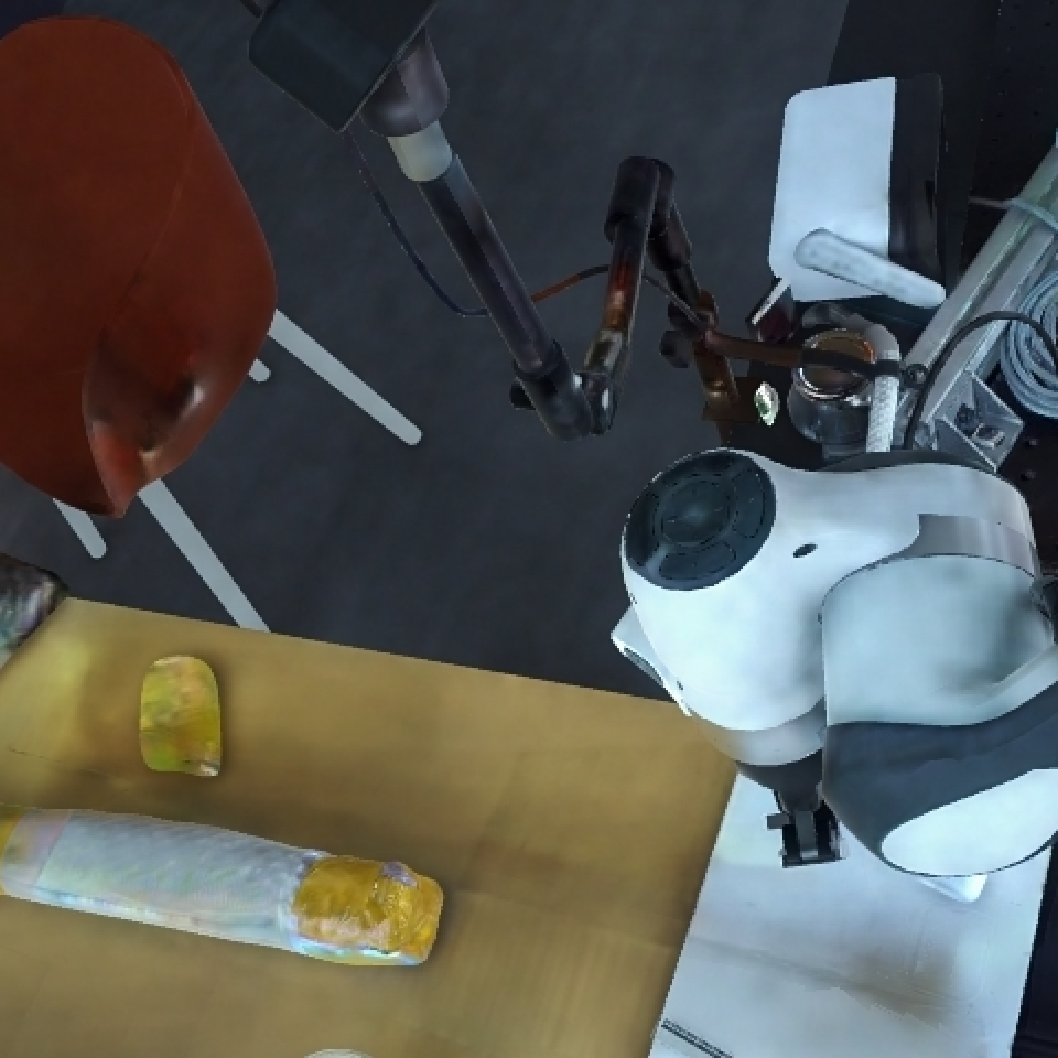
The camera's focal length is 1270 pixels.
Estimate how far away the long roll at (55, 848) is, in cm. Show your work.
Actual size ~ 7.1 cm
Endpoints: (44, 903), (63, 809)
Size in pixels = sqrt((63 - 44)**2 + (903 - 809)**2) = 96 px
Depth = focal length * actual size / size in pixels = 1270 * 7.1 / 96 = 93.9 cm
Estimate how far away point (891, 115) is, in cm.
91.7
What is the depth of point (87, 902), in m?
0.95
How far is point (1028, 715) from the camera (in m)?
0.45
